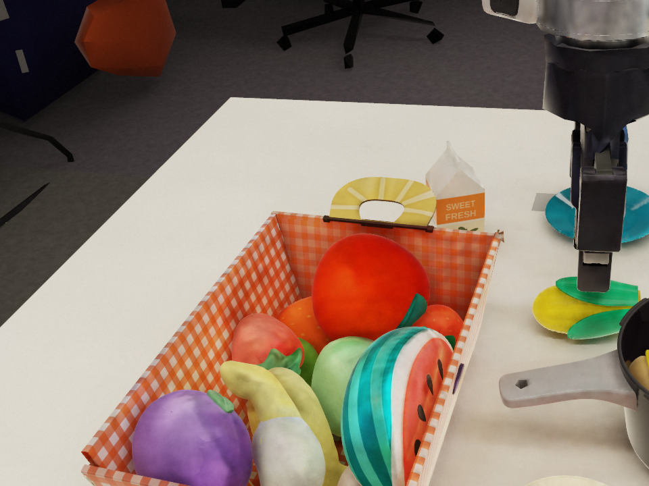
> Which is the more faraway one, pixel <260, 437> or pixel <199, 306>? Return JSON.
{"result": "pixel <199, 306>"}
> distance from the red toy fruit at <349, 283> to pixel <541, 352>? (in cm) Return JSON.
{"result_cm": 16.6}
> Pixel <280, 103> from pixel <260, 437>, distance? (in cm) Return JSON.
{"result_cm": 63.2}
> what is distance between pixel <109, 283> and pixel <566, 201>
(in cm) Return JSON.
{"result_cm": 42.1}
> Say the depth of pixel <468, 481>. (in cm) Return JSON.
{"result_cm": 53.6}
